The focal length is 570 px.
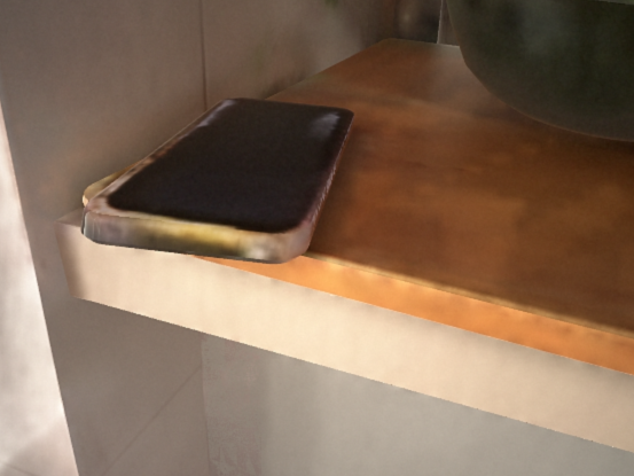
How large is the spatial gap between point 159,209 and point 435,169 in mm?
138

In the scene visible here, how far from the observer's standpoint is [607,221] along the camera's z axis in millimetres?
234

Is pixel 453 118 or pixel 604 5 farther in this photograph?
pixel 453 118

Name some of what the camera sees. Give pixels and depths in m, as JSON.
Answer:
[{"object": "black phone", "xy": [190, 193], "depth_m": 0.214}]

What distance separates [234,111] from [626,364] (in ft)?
0.72

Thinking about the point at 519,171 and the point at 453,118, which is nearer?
the point at 519,171

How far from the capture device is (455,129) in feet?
1.10

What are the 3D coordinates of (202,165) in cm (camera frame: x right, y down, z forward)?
(-4.7, -3.0, 23.8)

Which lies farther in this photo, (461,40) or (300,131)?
(461,40)

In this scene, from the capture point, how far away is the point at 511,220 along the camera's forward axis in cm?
23.1

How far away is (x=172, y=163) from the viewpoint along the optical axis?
23.9cm

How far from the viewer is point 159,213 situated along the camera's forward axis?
7.79 inches

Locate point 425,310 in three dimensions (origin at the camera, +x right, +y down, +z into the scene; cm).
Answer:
(3.7, 2.4, 19.3)

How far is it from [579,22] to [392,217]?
0.14 metres

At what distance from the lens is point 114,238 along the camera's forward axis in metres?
0.20

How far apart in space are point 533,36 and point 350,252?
0.559 feet

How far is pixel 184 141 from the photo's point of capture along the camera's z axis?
263mm

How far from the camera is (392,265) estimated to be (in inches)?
7.73
